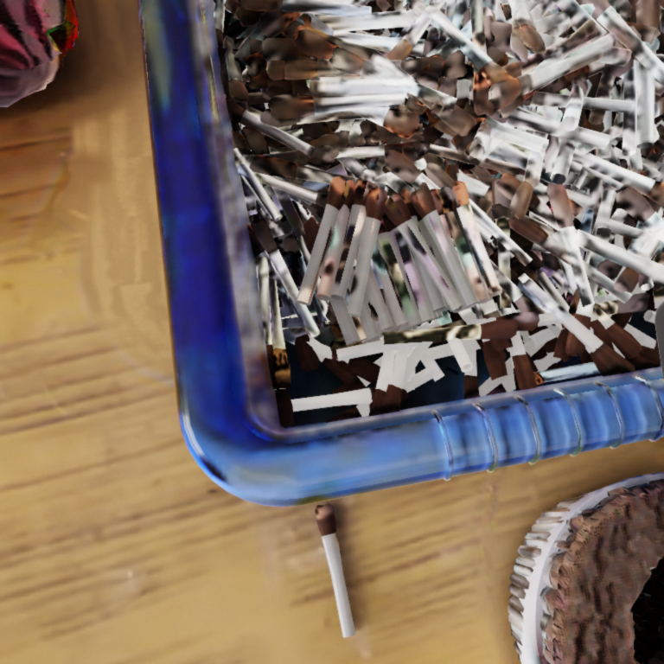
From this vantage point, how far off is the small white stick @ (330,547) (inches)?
about 6.0 inches
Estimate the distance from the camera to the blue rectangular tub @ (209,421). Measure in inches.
about 3.6 inches
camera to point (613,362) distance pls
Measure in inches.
about 5.5 inches
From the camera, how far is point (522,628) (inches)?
about 5.5 inches
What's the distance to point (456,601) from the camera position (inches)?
about 6.1 inches
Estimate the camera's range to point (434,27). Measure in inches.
about 6.2 inches
